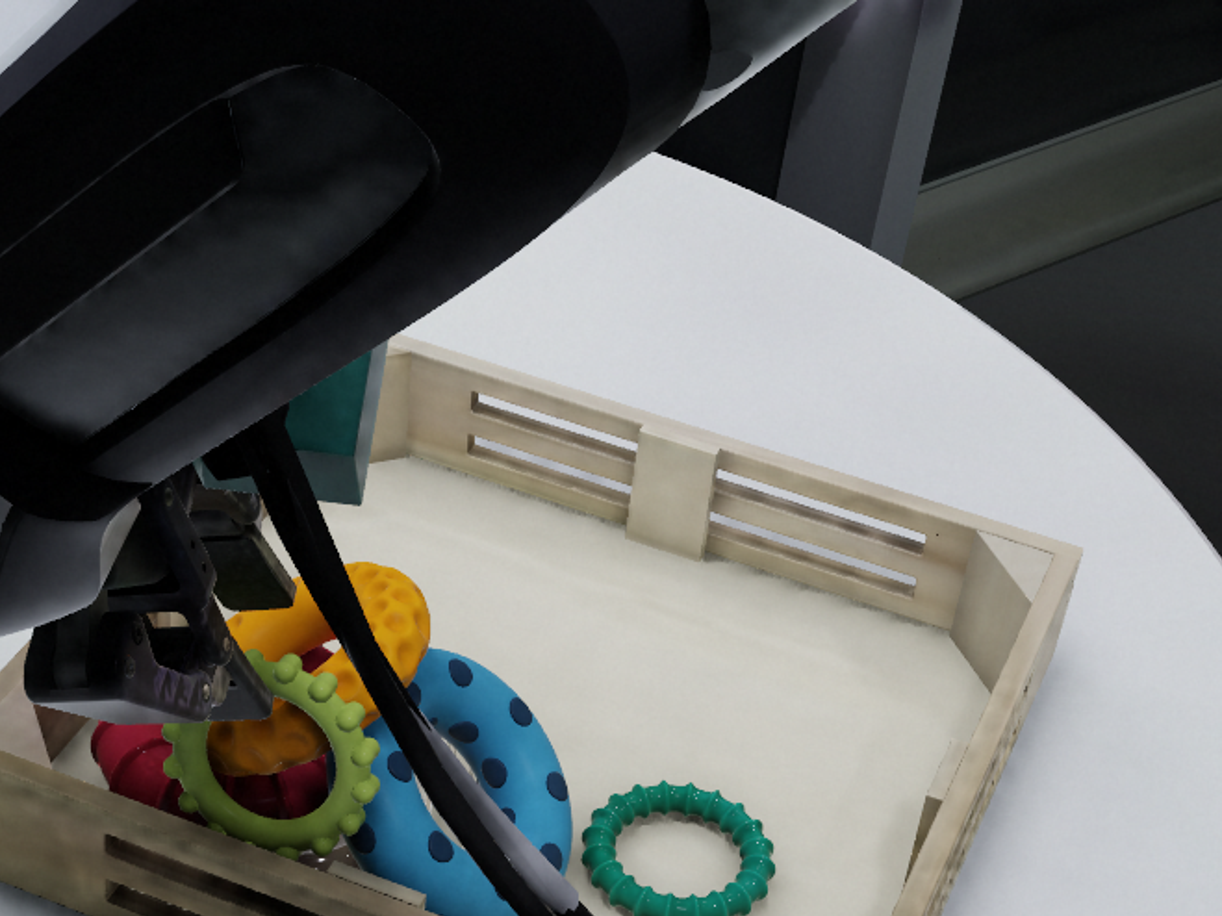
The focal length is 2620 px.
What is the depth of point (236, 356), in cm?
36.6
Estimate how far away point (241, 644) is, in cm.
83.8
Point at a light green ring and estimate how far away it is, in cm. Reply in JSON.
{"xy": [347, 792], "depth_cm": 78.0}
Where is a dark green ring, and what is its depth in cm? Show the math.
Position in the image: (611, 820)
Endpoints: (586, 849), (773, 862)
Apparent span = √((773 − 586)² + (862 − 849)²) = 187 px
Physical span ≈ 6.2 cm
Distance = focal length × physical span / apparent span = 2620 × 6.2 / 187 = 86.9 cm
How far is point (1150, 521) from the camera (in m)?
1.044
